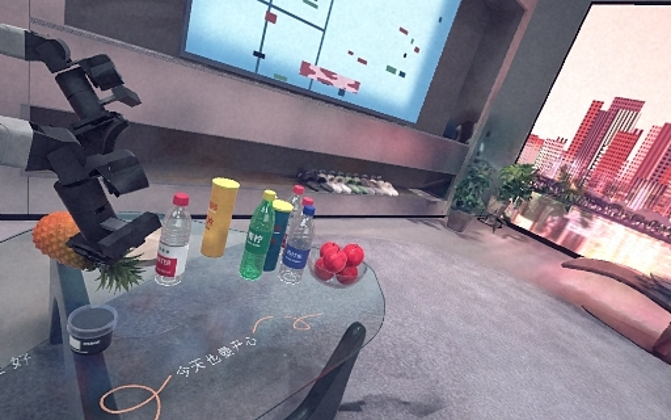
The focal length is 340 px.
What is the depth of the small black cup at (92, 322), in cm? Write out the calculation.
Actual size ~ 8.4 cm
Edge pixels: (92, 304), (92, 355)
Size in pixels = 355 - 304 = 51 px
Depth = focal length * actual size / size in pixels = 340 * 8.4 / 51 = 56.0 cm
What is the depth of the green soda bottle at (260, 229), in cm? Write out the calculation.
Actual size ~ 22.1 cm
Edge pixels: (248, 279), (268, 200)
Size in pixels = sqrt((268 - 248)**2 + (279 - 200)**2) = 81 px
Depth = focal length * actual size / size in pixels = 340 * 22.1 / 81 = 92.8 cm
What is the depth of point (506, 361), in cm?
156.8
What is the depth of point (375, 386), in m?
1.19
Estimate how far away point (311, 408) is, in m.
0.88
